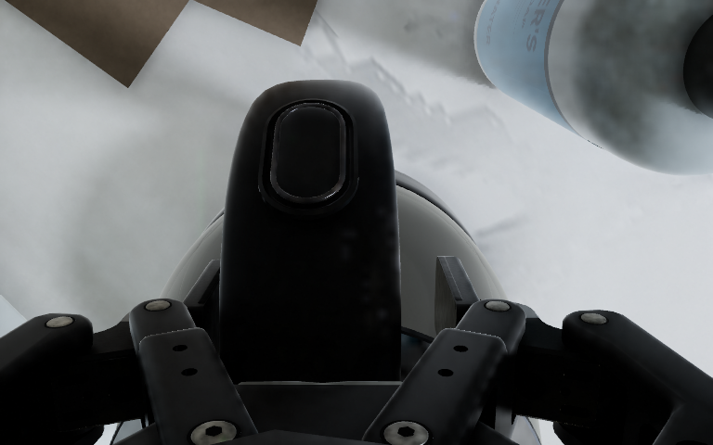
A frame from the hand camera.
camera range to pixel 639,41 ... 149 mm
depth reading for pixel 284,425 ... 97 mm
greater camera distance (pixel 409,437, pixel 389,190) ... Pixel 389,190
depth difference (pixel 483,46 farther than pixel 314,194) ... 146 mm
estimated 3D distance, pixel 314,194 to pixel 284,425 ... 55 mm
pixel 223,298 camera depth ... 139 mm
